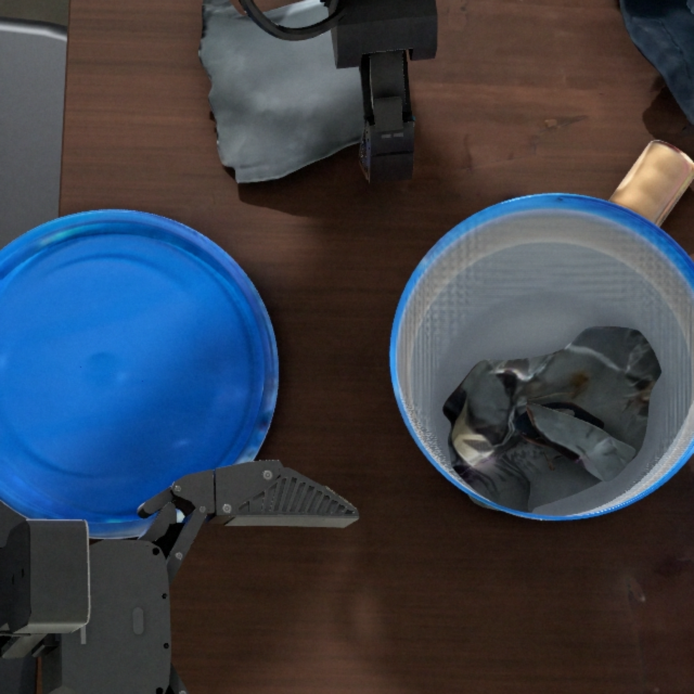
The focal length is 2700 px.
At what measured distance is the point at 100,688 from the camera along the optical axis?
129.8 cm

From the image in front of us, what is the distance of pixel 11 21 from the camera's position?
205.3 cm

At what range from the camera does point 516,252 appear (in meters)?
1.495

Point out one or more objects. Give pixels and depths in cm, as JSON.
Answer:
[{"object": "pointed grey fabric scrap", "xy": [575, 437], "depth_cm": 150.5}]

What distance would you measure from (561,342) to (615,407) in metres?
0.060

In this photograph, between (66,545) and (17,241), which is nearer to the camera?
(66,545)

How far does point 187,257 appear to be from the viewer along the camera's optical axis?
156.4 cm

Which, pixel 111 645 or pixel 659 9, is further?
pixel 659 9

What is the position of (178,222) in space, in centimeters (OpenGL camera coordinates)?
(-9.8, 7.2, -156.3)

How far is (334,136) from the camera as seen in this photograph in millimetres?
1565

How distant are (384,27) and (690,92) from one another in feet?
0.745

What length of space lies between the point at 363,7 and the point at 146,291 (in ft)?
0.764

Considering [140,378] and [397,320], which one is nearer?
[397,320]

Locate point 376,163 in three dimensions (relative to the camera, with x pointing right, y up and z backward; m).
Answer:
(0.017, 0.102, -1.501)

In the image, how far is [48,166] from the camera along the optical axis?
2022 millimetres

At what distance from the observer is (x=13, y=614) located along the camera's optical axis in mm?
1234

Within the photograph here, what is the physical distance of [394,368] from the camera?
4.642 ft

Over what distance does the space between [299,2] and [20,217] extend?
475 millimetres
